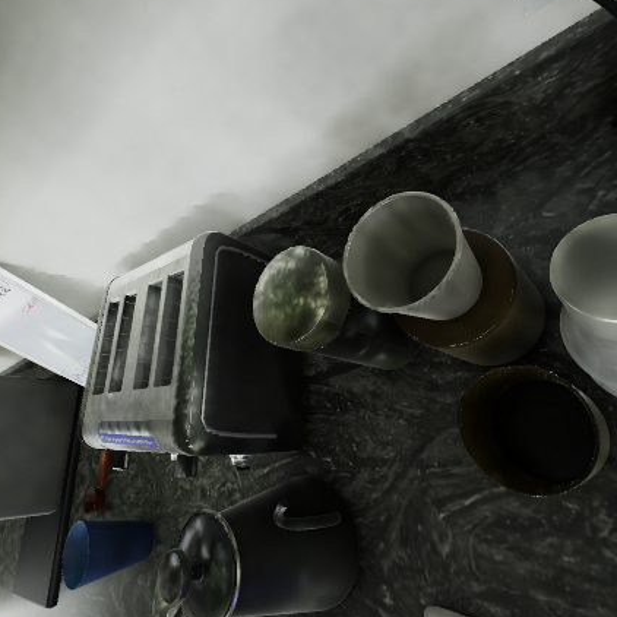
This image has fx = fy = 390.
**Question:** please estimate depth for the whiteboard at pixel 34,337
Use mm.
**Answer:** about 742 mm

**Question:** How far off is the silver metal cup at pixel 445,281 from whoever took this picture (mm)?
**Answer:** about 244 mm

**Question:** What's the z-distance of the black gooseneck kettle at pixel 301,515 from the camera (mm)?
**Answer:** about 426 mm

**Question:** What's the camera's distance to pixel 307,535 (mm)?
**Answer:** about 413 mm

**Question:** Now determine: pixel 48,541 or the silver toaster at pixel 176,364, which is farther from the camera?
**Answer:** pixel 48,541

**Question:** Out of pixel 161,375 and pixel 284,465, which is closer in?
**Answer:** pixel 161,375

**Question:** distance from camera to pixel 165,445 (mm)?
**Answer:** about 416 mm

